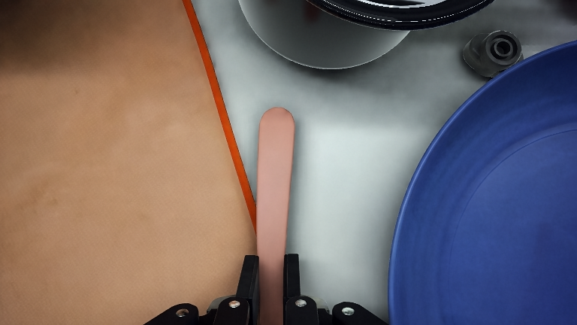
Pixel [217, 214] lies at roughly 211 millimetres from the camera.
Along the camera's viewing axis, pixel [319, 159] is 217 millimetres out.
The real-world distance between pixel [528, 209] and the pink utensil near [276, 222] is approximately 135 millimetres.
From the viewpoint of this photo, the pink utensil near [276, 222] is 195 millimetres away.
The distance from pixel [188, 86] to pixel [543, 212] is 204 millimetres.
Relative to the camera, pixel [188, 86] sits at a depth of 221 millimetres.
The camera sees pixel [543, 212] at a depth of 208 millimetres.
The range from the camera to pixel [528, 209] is 209 millimetres.
